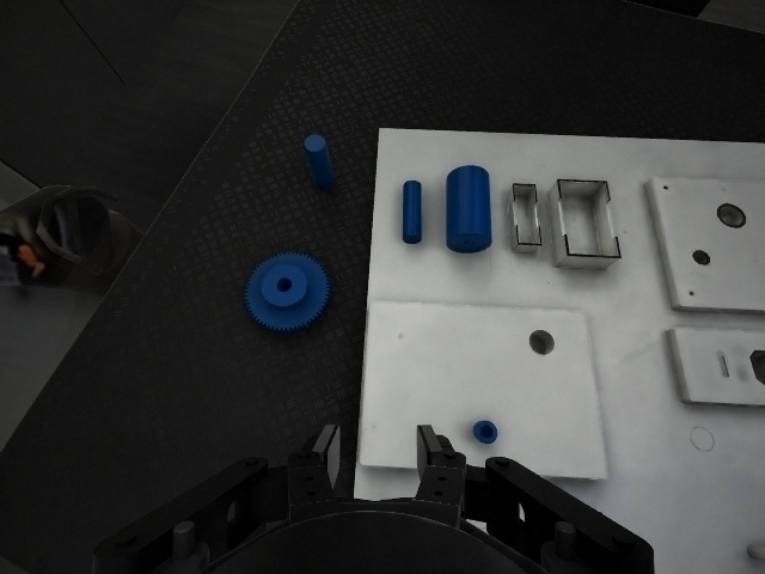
[INFO] lateral and vertical end effector move to the thin blue cylinder at (412, 211): Right by 1 inch, up by 6 inches.
[INFO] fingertip offset to the blue peg at (319, 159): Left by 2 inches, up by 7 inches, forward by 3 inches.
[INFO] lateral correction for the spot at pixel (215, 423): Left by 4 inches.
[INFO] forward distance from the gripper tips along the approach axis to the thin blue cylinder at (412, 211): 4 inches.
[INFO] axial distance tip to the large blue gear at (285, 313): 3 inches.
[INFO] TCP to the large blue cylinder at (477, 220) along tool axis: 3 inches.
[INFO] the large blue gear at (285, 313) sideways correction: Left by 3 inches.
